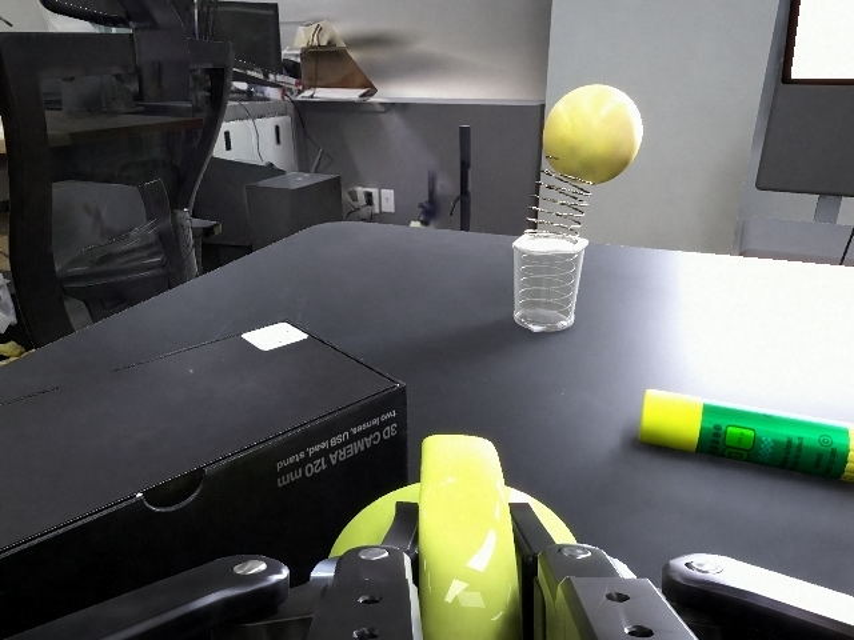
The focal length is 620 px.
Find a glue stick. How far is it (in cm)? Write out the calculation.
Pixel: (791, 451)
Opposite edges: (773, 466), (782, 412)
Apparent size = sqrt((782 - 773)^2 + (466 - 412)^2) = 55 px
Actual size ≈ 2.9 cm
Distance = focal length * actual size / apparent size = 620 * 2.9 / 55 = 32.7 cm
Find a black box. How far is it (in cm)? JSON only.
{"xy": [148, 452], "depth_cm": 22.0}
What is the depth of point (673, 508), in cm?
30.6
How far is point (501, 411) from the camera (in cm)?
39.1
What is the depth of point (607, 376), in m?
0.43
